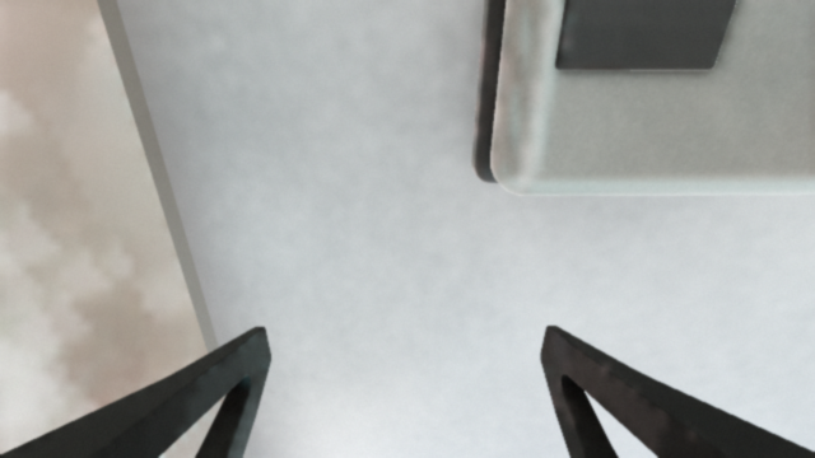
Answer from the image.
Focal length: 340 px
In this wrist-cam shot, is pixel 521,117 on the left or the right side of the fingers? right
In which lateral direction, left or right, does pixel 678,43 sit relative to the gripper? right
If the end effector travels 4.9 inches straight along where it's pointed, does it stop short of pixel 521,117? yes
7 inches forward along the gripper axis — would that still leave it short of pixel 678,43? yes
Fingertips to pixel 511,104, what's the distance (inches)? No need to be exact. 12 inches
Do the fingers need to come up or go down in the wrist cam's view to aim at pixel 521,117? up
